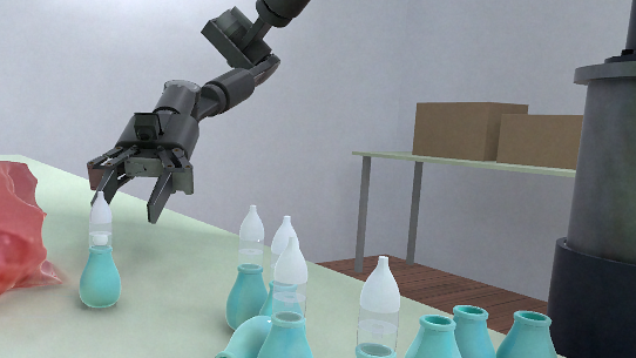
Prompt: Which of the teal bulb at <94, 290> and point <144, 274> is at the front, depth-wise?
Response: teal bulb at <94, 290>

Prompt: Please report the distance between the lens and point <238, 49>. Use cm. Number only.
Response: 104.8

Prompt: Which object lies further away from the lens, point <204, 351> or point <62, 296>?
Response: point <62, 296>

Prompt: Please tell me the depth of point <181, 267> as seen from the camera. Use cm. Number only.
Response: 60.4

Prompt: depth check: point <18, 357> vs point <631, 175>, which is farther
Response: point <631, 175>

Prompt: Next, the distance between point <18, 357> and the teal bulb at <94, 290>. Use cm. Number only.
Response: 10.3

